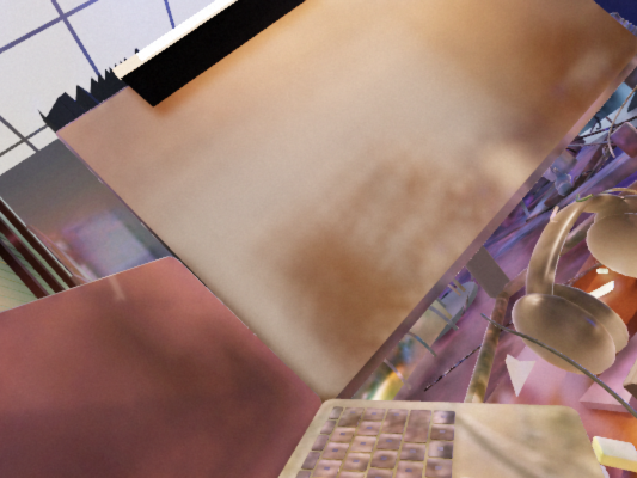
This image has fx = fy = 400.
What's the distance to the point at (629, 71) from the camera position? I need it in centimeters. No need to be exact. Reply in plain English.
Around 56 cm.

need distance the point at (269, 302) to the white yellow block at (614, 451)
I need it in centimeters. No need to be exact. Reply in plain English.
My estimate is 30 cm.

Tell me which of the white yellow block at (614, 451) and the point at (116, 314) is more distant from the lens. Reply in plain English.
Probably the point at (116, 314).

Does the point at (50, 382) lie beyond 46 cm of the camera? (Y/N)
N.

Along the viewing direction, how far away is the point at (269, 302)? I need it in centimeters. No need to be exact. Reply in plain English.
42 cm or so.

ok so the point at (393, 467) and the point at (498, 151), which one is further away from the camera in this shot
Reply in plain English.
It would be the point at (498, 151).

